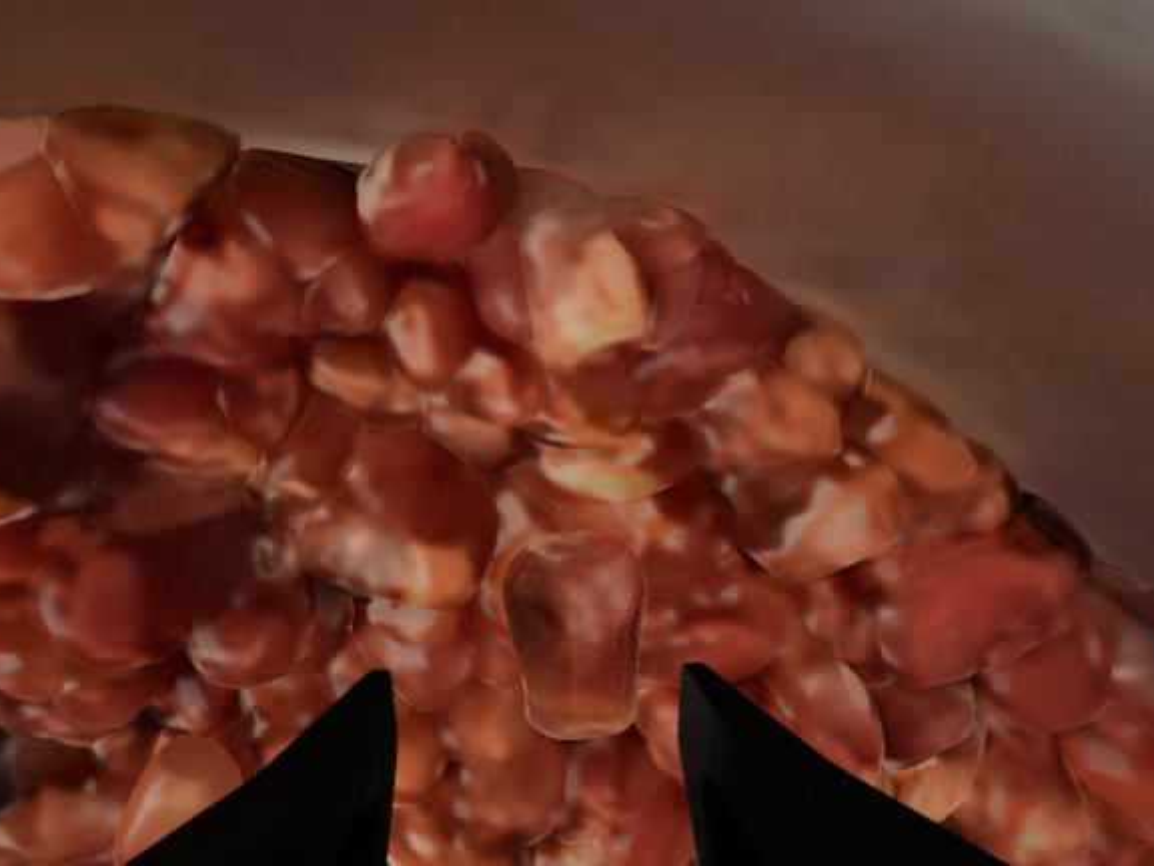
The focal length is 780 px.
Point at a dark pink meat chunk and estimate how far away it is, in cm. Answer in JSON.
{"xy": [596, 660], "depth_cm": 11.9}
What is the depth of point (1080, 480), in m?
0.129
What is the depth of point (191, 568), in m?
0.143
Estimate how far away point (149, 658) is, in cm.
13.7
